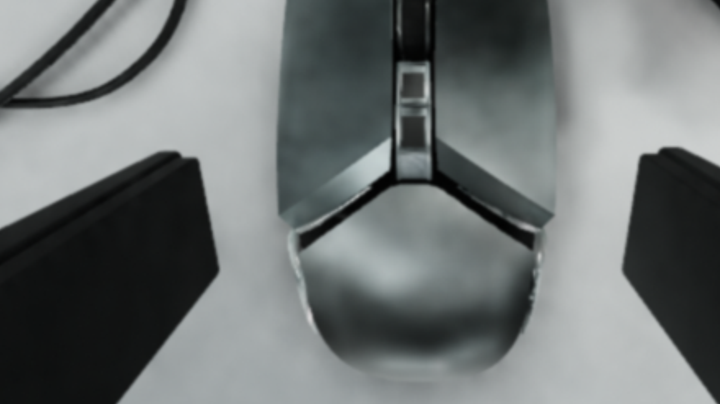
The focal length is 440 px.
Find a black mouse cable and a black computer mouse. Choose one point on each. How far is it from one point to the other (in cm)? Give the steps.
Black mouse cable: at (12, 89), depth ≈ 12.0 cm
Black computer mouse: at (454, 26), depth ≈ 9.5 cm
Offset across the image ≈ 11.8 cm
Depth offset = 12.0 - 9.5 = 2.5 cm
Total distance = sqrt(offset across the image^2 + depth offset^2) = sqrt(11.8^2 + 2.5^2) = 12.1 cm
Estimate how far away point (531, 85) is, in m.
0.098
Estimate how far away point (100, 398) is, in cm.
5.1
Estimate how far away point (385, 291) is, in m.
0.097
